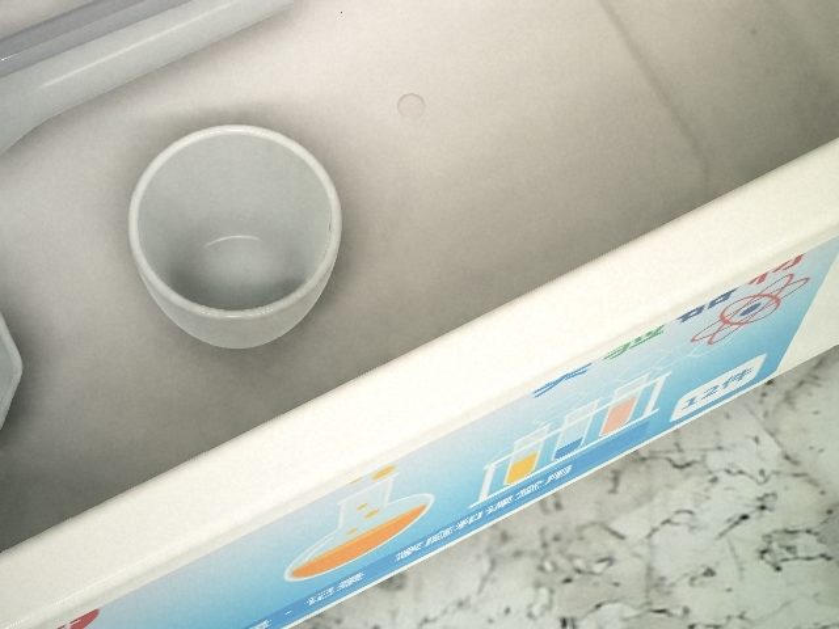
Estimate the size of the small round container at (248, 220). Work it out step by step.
True size: about 4.5 cm
Edge pixels: (158, 154), (311, 307)
Size in pixels = sqrt((311 - 158)^2 + (307 - 154)^2) = 216 px
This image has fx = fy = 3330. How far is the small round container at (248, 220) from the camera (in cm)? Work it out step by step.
Depth = focal length * true size / size in pixels = 3330 * 4.5 / 216 = 69.4 cm
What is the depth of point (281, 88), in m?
0.740
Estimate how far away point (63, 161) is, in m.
0.731
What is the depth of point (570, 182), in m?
0.734
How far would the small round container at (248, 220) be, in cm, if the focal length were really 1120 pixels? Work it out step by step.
Depth = focal length * true size / size in pixels = 1120 * 4.5 / 216 = 23.3 cm
